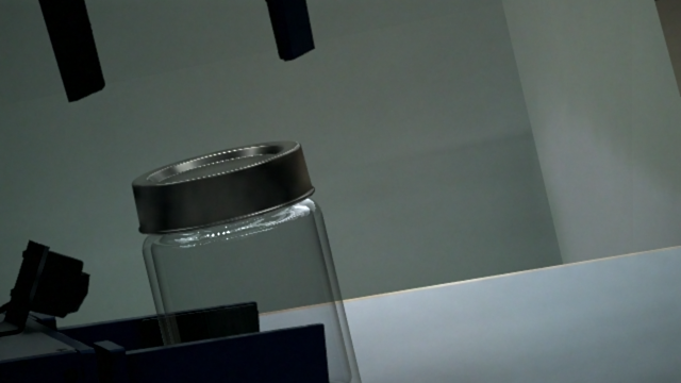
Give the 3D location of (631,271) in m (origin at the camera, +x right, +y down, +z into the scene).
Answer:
(0.133, 0.037, 1.211)

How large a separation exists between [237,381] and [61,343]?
74mm

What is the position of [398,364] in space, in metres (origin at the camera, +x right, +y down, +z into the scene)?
(0.025, 0.074, 1.133)

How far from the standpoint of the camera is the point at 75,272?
1048 millimetres

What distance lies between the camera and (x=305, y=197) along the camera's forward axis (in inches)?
41.85

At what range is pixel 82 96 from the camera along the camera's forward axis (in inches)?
42.54

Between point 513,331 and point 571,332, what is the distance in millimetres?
36

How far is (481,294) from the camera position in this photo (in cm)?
124.0

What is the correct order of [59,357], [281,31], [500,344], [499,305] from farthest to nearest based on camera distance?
[499,305] → [500,344] → [281,31] → [59,357]

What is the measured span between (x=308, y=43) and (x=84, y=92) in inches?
3.76

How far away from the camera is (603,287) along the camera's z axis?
1.191 meters

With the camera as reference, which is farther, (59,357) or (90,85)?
(90,85)

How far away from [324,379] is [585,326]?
132 mm

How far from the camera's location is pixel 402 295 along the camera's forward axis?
1282 mm

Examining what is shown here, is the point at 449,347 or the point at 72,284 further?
the point at 449,347

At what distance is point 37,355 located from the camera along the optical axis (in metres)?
0.981

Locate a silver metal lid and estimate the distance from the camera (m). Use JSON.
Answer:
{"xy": [238, 199], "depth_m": 1.044}

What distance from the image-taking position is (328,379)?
41.44 inches
